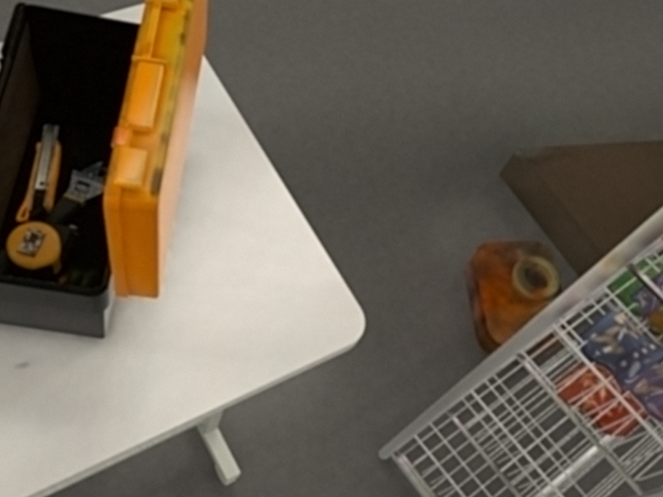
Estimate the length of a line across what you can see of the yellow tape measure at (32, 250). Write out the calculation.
Physical size ≈ 6.8 cm
Endpoints: (5, 246), (66, 255)
Apparent size = √((66 − 5)² + (255 − 246)²) = 62 px
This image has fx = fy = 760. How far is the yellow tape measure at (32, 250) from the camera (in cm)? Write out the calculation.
Distance = focal length × physical size ÷ apparent size = 760 × 6.8 ÷ 62 = 83.4 cm
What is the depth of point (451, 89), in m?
2.130
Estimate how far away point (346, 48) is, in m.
2.147
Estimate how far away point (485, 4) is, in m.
2.303
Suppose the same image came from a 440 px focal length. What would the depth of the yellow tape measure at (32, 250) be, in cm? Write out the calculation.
Distance = focal length × physical size ÷ apparent size = 440 × 6.8 ÷ 62 = 48.3 cm
